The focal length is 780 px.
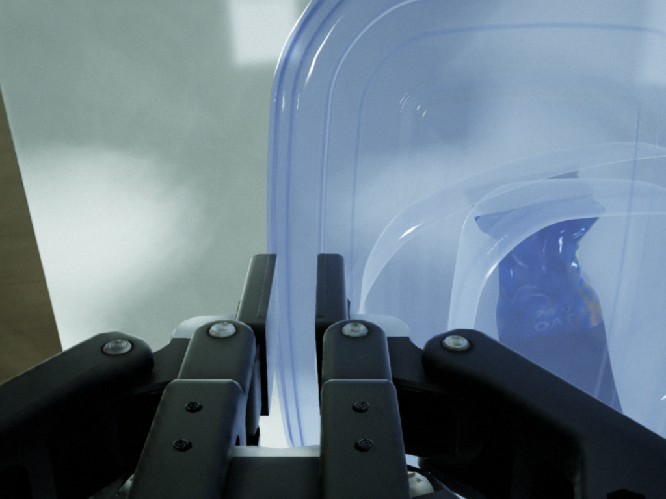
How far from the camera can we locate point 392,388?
0.396 ft

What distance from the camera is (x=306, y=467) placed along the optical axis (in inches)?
4.43

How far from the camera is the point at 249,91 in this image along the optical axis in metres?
0.272

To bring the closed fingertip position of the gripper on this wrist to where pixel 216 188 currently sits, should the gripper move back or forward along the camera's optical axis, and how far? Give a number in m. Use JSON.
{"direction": "forward", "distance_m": 0.095}

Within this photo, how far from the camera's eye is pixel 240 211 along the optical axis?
0.289 metres

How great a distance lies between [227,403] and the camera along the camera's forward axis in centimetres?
11.6

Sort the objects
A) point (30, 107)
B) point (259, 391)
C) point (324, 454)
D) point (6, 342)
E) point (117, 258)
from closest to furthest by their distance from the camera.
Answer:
point (324, 454), point (259, 391), point (30, 107), point (117, 258), point (6, 342)

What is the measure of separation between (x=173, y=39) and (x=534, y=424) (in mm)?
193

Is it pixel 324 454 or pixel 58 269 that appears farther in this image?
pixel 58 269

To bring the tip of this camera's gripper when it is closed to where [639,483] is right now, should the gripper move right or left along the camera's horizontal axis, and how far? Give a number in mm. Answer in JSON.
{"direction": "right", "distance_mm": 50}

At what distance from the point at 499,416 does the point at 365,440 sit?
4.1 cm

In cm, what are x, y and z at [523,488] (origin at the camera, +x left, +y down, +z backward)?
(-3.1, 3.9, -12.7)

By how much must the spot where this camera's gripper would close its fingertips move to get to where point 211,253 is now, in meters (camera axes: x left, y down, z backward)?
(0.038, -0.009, -0.105)

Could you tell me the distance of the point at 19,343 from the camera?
4.340 feet

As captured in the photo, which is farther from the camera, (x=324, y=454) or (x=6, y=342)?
(x=6, y=342)

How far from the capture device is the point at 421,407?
0.139m

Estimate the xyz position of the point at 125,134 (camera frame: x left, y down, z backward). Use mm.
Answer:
(74, -41, -275)

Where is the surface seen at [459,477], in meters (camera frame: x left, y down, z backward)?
(-0.023, 0.041, -0.140)

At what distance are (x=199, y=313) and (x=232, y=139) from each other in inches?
2.83

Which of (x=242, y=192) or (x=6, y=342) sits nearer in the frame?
(x=242, y=192)

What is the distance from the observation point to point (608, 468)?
0.353 feet

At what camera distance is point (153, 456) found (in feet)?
0.344

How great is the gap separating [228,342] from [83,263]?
171mm

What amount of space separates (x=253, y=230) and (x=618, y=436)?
0.196m

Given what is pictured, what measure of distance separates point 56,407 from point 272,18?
0.174 m

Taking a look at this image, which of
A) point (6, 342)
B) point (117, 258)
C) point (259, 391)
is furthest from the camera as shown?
point (6, 342)

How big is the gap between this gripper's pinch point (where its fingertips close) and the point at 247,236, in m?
0.107
